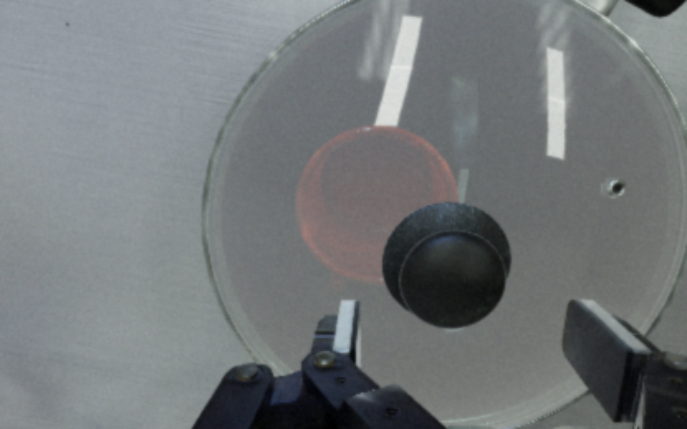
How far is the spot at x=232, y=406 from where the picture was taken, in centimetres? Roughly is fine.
The distance from the camera to the spot at x=232, y=406 is 10 cm.
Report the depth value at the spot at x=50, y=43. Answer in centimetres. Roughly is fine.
From the lens, the spot at x=50, y=43 is about 33 cm away.
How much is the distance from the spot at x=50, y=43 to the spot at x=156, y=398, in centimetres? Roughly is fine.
Measured in 3D, the distance from the spot at x=50, y=43 to the spot at x=156, y=398 is 29 cm.
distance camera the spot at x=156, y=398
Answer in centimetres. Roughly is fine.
From the lens, the spot at x=156, y=398 is about 40 cm away.
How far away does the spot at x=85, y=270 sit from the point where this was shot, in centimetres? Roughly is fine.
By my estimate, the spot at x=85, y=270 is 37 cm from the camera.
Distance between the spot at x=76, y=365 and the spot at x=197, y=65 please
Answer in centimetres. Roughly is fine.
As the crow flies, the spot at x=76, y=365 to the spot at x=197, y=65 is 28 cm.
